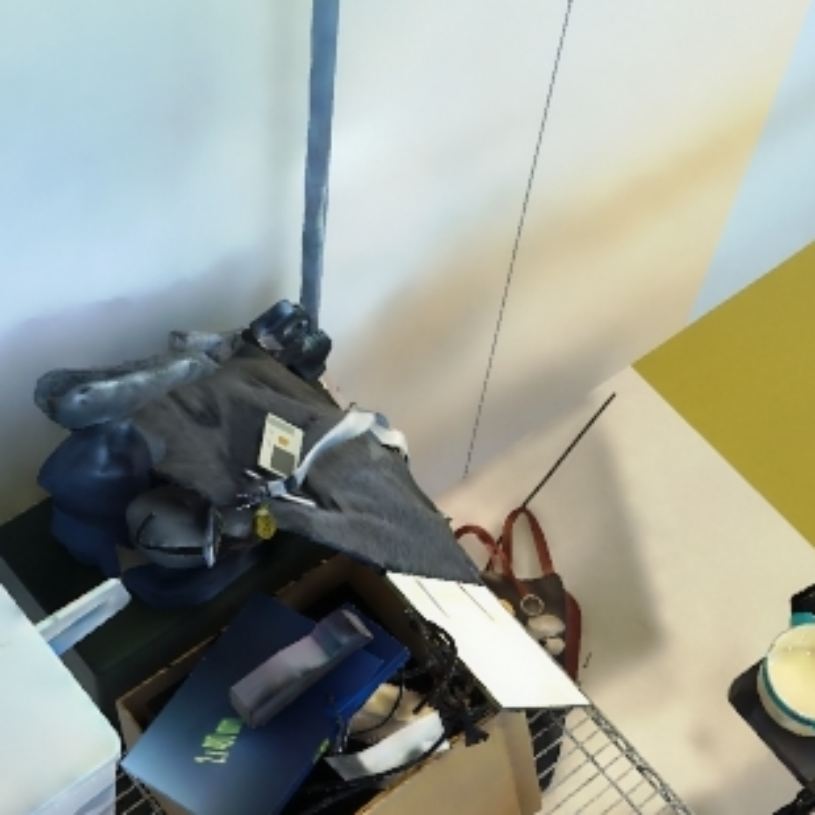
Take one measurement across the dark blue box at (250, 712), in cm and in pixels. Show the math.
Physical size ~ 25.1 cm
Edges: (176, 804), (337, 607)
Size in pixels = sqrt((337 - 176)**2 + (804 - 607)**2) = 254 px
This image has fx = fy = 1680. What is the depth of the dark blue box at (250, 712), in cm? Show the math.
Depth = focal length * physical size / size in pixels = 1680 * 25.1 / 254 = 166.0 cm
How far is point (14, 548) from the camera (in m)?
1.819
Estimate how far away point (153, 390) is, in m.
1.762
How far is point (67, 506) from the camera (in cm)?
175.8
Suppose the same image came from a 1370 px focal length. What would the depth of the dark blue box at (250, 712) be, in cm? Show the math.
Depth = focal length * physical size / size in pixels = 1370 * 25.1 / 254 = 135.4 cm
